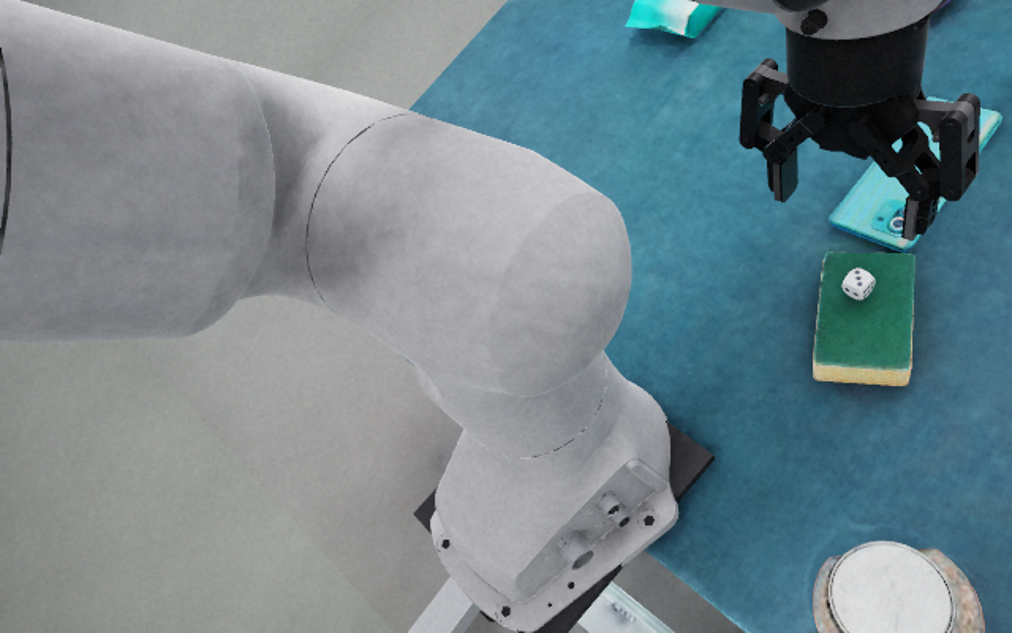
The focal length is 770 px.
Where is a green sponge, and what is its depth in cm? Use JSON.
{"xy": [886, 353], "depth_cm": 57.7}
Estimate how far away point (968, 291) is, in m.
0.60
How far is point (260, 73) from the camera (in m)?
0.32
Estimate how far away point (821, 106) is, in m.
0.48
